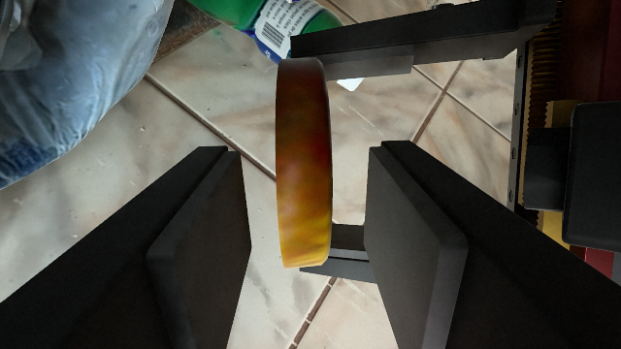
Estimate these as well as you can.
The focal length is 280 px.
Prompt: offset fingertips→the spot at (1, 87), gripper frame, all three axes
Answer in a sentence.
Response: Along the gripper's own axes, the spot at (1, 87) is offset from the fingertips by 229 millimetres to the left, 10 millimetres up and 171 millimetres forward.

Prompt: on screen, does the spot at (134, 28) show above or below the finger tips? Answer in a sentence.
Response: In the image, the spot at (134, 28) is above the finger tips.

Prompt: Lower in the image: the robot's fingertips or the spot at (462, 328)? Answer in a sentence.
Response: The spot at (462, 328) is lower in the image.

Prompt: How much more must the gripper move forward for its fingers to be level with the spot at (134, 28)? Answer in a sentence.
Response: The forward distance from the fingertips along the approach axis to the spot at (134, 28) is 176 millimetres.

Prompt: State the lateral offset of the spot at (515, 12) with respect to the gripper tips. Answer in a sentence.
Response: The left-right offset of the spot at (515, 12) with respect to the end effector is 53 millimetres to the right.

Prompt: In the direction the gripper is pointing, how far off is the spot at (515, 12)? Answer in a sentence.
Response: The gripper's remaining advance to be level with the spot at (515, 12) is 19 millimetres.

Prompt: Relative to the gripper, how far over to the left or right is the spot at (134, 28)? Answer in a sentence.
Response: The off-center distance of the spot at (134, 28) from the gripper centerline is 123 millimetres to the left.

